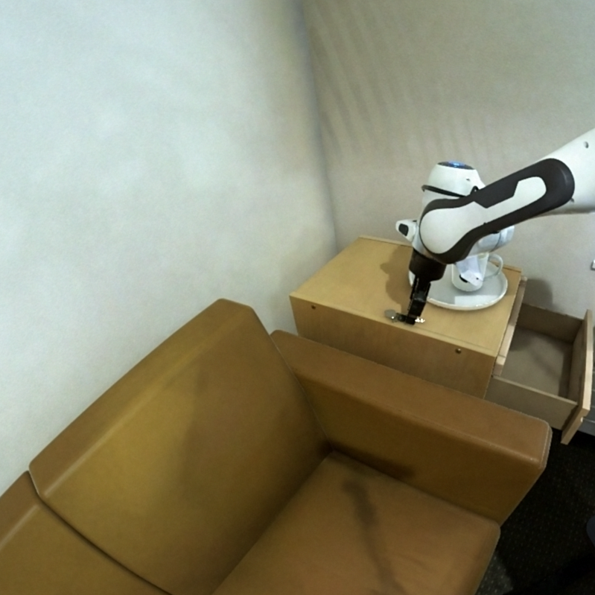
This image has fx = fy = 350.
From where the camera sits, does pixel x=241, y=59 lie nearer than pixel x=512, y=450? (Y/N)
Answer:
N
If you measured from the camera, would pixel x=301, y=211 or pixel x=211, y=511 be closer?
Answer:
Pixel x=211, y=511
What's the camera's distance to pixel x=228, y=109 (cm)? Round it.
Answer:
84 centimeters
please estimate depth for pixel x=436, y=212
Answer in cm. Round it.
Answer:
47 centimeters
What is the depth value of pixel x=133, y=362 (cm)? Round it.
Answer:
80 centimeters
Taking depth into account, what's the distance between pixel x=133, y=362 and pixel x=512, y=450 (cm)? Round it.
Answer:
85 centimeters
